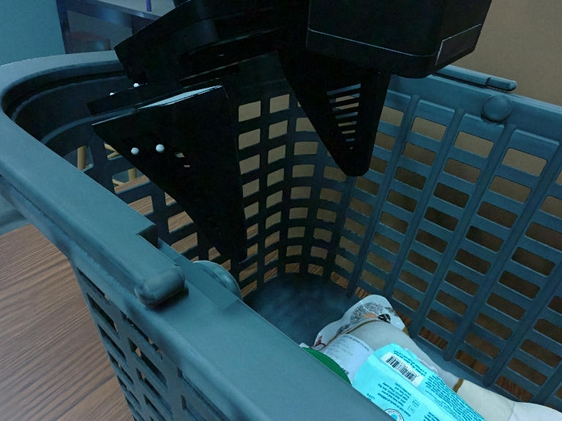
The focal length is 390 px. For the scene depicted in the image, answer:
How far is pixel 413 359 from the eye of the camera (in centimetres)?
31.3

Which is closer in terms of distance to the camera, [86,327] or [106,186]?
[106,186]

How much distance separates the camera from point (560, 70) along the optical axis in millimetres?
305

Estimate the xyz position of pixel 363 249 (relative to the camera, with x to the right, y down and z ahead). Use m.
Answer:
(0.081, 0.038, 0.384)

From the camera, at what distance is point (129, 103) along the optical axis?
13.2 centimetres

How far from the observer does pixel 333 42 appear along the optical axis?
0.116m

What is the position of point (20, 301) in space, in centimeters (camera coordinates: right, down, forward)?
(-27.6, 9.6, 41.2)

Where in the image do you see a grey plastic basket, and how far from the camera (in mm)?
[200,306], 84 mm

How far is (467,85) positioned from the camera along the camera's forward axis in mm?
288

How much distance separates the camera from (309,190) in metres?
0.494

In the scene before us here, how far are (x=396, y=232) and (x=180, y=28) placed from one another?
280 millimetres

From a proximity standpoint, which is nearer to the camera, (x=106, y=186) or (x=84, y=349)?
(x=106, y=186)

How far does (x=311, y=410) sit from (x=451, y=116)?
0.282 m

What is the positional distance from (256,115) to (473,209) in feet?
0.957

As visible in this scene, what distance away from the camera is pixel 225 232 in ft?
0.539

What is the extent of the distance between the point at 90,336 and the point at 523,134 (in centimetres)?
41.6

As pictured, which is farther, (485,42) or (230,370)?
(485,42)

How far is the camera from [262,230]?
0.370m
